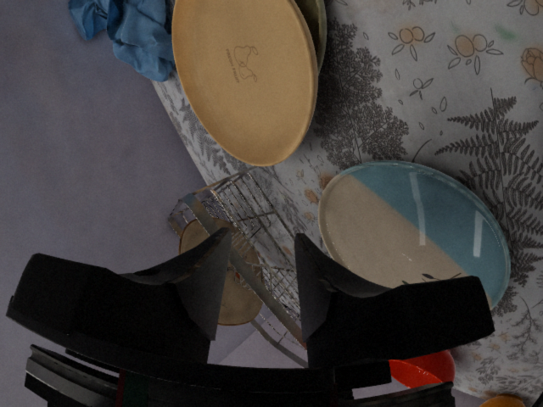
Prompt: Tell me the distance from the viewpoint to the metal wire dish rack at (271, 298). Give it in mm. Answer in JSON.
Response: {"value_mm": 279}

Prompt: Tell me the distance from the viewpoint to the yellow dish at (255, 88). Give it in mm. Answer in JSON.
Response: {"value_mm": 217}

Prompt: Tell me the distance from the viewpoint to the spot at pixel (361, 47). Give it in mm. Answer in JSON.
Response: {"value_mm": 140}

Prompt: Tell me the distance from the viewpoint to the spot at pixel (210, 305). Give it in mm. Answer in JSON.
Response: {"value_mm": 104}

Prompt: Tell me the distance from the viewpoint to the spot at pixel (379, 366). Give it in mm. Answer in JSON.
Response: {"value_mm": 67}

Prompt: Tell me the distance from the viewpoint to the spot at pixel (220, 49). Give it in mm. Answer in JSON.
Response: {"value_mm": 218}

